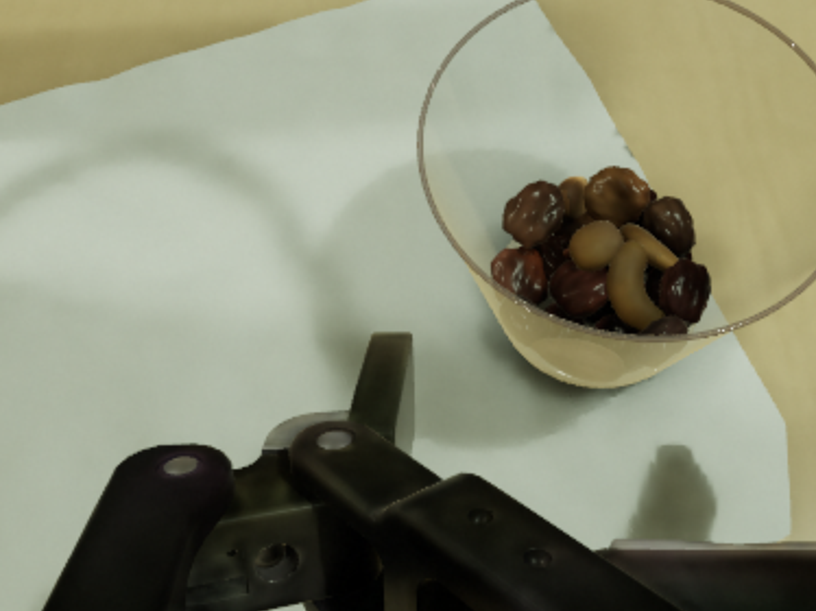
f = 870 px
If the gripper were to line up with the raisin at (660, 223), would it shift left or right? Right
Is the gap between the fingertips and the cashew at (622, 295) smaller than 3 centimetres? No
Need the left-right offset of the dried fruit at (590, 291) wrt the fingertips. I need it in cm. 0.3 centimetres left
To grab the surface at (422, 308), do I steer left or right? Left
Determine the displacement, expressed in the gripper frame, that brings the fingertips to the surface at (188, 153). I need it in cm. 11.5 centimetres left / 2.1 centimetres up / 9.5 centimetres forward
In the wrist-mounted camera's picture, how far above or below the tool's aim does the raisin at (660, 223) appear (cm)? 1.0 centimetres up
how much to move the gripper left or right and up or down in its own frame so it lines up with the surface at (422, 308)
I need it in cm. 4.7 centimetres left / 1.2 centimetres down
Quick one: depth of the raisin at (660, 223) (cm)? 22.4 centimetres
